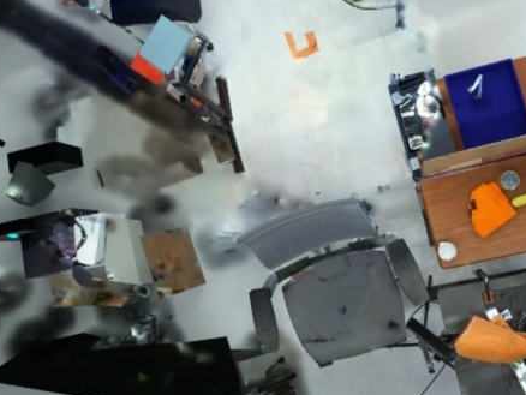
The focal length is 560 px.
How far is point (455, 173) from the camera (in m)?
2.147
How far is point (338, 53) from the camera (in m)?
3.093
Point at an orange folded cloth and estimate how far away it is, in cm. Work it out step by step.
Location: (482, 207)
Edge pixels: (474, 190), (499, 226)
Size in the image = sqrt((499 - 474)^2 + (226 - 190)^2) = 44 px
Real size ≈ 15.8 cm
Depth = focal length * real size / size in the image = 560 * 15.8 / 44 = 201.1 cm
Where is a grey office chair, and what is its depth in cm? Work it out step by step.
Location: (354, 304)
Edge pixels: (251, 304), (412, 254)
Size in the image = sqrt((412 - 251)^2 + (304 - 254)^2) = 169 px
Real size ≈ 65.7 cm
Depth = focal length * real size / size in the image = 560 * 65.7 / 169 = 217.7 cm
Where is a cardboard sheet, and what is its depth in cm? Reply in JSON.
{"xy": [436, 167], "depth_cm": 210.9}
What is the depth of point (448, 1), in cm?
301.6
